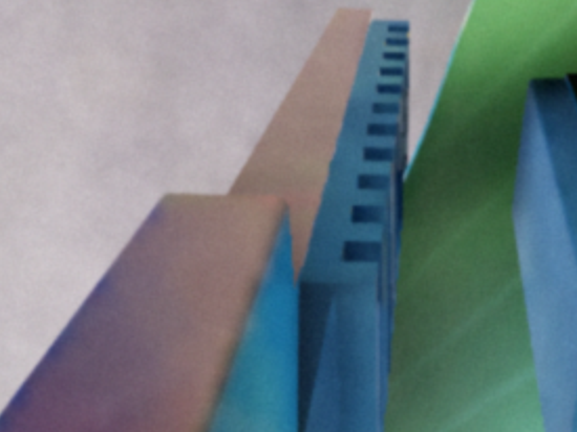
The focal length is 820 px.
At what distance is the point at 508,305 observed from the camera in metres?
0.08

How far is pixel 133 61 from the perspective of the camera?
0.16 meters

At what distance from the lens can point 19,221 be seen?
0.18 meters

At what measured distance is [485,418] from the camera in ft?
0.31

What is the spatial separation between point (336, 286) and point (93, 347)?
15 mm

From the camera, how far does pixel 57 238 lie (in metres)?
0.18

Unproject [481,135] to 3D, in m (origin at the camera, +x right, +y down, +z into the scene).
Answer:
(0.017, -0.007, 0.070)

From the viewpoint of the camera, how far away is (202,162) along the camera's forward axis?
0.17 meters

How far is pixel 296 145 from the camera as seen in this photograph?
5.5cm

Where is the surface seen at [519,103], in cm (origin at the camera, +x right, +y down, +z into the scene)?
(2.0, -1.0, 6.7)

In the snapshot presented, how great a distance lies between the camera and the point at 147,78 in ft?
0.54

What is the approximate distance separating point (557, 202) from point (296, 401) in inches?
0.79

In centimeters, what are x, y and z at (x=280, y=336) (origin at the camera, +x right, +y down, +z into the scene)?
(0.0, 0.5, 3.7)

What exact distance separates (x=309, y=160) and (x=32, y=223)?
139 mm

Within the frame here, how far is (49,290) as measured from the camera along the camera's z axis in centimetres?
18.9
